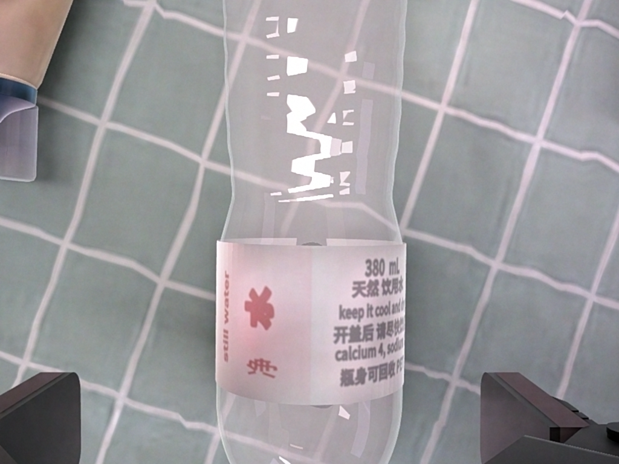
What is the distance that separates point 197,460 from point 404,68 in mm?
165

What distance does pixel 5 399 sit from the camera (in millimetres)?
107

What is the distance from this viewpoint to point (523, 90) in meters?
0.225

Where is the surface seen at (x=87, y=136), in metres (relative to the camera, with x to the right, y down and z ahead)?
(-0.082, -0.035, 0.225)

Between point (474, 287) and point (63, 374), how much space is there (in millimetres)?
151

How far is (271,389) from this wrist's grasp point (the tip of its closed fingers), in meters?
0.034

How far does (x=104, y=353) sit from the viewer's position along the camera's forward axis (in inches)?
8.94

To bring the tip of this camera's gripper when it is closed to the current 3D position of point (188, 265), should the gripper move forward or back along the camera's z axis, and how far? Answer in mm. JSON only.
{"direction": "forward", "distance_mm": 91}

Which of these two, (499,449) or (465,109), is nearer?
(499,449)

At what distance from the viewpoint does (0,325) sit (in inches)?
8.92

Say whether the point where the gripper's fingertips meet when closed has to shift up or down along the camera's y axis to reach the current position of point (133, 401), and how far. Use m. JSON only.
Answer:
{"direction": "down", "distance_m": 0.024}

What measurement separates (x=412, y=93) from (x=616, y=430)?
16.2cm

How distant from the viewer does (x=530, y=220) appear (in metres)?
0.225

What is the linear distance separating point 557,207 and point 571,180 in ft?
0.036

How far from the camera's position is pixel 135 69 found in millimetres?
225

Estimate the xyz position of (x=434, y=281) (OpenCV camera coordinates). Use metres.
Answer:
(0.046, 0.018, 0.226)

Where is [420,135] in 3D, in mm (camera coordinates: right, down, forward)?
(41, -36, 226)

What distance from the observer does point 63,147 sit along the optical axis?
225 millimetres

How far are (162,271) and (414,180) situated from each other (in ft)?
0.327

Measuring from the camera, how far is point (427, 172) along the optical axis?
0.226m

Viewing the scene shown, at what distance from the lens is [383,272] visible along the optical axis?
175 millimetres

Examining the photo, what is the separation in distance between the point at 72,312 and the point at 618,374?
0.204m

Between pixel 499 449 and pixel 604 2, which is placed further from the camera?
pixel 604 2

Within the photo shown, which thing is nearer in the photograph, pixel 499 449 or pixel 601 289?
pixel 499 449

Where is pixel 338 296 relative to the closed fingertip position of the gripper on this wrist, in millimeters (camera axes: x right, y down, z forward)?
(14, -22, 32)
